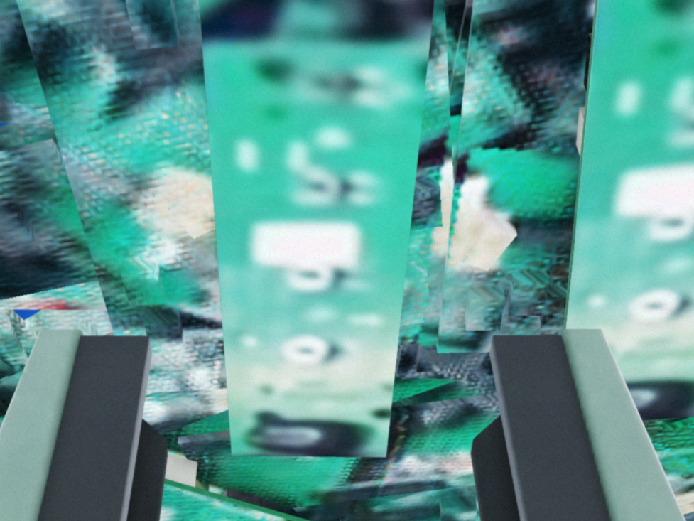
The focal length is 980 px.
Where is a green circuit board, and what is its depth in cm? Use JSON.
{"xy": [325, 83], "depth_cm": 11.5}
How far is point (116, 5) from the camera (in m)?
0.117
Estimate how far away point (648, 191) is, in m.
0.125
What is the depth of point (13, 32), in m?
0.123
